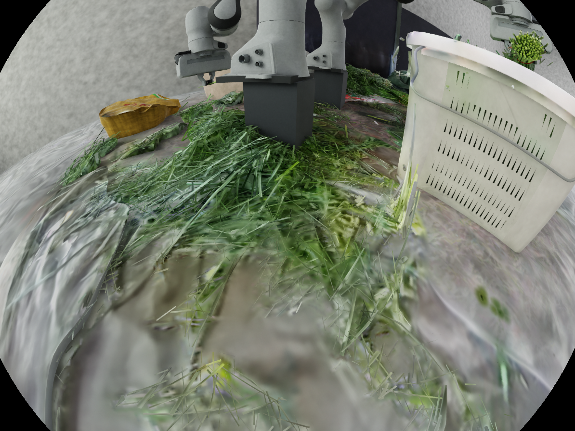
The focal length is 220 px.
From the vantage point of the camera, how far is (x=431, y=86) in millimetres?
319

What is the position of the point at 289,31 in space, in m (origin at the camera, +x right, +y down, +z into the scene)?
(0.006, -0.402, 0.363)

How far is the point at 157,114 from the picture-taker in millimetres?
779

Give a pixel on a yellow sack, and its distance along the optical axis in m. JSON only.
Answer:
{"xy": [151, 113], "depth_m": 0.752}

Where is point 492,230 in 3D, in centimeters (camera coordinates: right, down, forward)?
(45.8, 3.3, 33.9)

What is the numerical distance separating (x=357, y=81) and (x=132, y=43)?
5.937 feet

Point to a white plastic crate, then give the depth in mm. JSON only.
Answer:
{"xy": [532, 212], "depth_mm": 241}

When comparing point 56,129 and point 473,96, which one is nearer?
point 473,96

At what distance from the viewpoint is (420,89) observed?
1.118 ft

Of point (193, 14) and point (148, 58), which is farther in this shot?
point (148, 58)

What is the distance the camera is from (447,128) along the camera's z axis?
1.119 feet

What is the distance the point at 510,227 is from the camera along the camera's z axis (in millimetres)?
297

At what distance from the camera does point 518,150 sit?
0.757 feet

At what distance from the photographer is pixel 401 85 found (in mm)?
1518

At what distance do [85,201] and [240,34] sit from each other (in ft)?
6.165

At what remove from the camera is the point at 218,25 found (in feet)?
1.461

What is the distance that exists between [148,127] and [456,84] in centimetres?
107.6

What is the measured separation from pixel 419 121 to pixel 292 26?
0.346 metres

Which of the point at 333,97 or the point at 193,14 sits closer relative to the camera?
the point at 193,14
